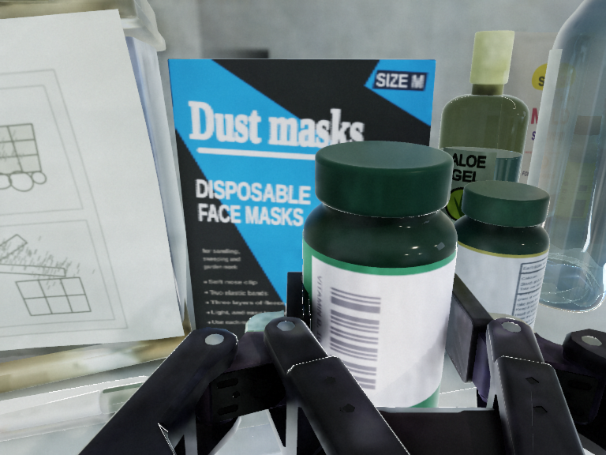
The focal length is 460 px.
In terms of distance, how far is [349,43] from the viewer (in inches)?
17.31

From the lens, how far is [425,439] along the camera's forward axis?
0.292ft

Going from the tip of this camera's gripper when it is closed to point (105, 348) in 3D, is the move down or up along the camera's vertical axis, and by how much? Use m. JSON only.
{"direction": "down", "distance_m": 0.042}

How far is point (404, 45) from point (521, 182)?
6.99 inches

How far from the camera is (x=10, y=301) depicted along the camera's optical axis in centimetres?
22.4

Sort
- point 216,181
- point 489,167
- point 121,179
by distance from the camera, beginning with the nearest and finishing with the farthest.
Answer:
point 121,179 → point 216,181 → point 489,167

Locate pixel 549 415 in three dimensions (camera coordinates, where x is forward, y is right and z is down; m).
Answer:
(0.086, 0.047, 0.035)

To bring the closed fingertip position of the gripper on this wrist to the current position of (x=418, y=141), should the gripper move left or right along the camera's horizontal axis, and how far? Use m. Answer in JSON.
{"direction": "right", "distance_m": 0.034}

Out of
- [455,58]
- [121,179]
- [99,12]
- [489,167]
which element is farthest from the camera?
[455,58]

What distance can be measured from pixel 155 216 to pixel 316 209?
11.0 centimetres

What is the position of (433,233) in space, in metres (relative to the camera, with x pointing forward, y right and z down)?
(0.131, 0.038, 0.002)

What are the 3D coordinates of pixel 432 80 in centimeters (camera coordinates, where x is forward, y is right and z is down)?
(22.0, 6.2, -7.1)

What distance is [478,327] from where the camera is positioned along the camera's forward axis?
132mm

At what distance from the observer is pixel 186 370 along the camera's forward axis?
10.3cm

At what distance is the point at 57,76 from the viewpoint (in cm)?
19.4

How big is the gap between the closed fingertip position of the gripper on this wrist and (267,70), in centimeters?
12.0

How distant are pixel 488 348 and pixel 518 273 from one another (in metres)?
0.123

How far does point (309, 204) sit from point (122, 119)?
0.100 metres

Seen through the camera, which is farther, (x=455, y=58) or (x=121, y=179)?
(x=455, y=58)

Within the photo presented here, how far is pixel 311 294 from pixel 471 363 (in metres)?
0.052

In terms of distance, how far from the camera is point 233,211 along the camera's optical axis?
0.245 m

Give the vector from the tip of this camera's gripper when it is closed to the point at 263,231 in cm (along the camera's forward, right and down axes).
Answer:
(7.7, -4.6, -2.3)

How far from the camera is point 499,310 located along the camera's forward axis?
0.770 ft

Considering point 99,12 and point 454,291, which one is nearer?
point 454,291

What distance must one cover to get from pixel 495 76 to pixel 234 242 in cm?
20.1

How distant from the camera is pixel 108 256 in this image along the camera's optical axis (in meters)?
0.228

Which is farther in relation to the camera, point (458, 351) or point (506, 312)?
point (506, 312)
